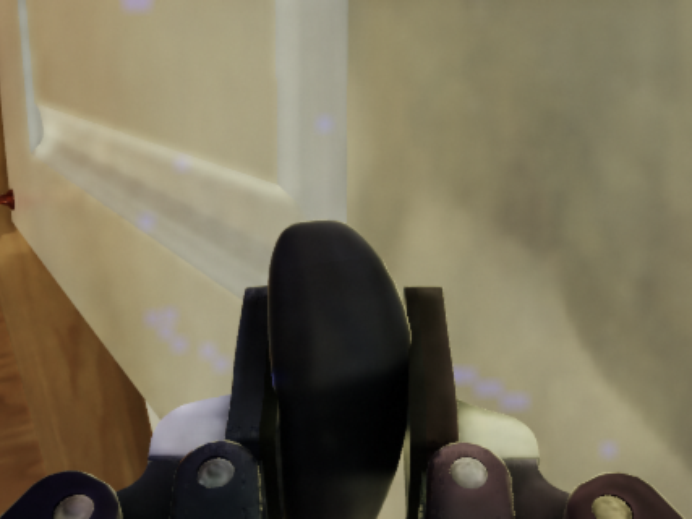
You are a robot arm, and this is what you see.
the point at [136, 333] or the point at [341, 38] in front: point at [341, 38]
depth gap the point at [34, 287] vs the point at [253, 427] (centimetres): 89.2
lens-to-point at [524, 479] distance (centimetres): 12.1
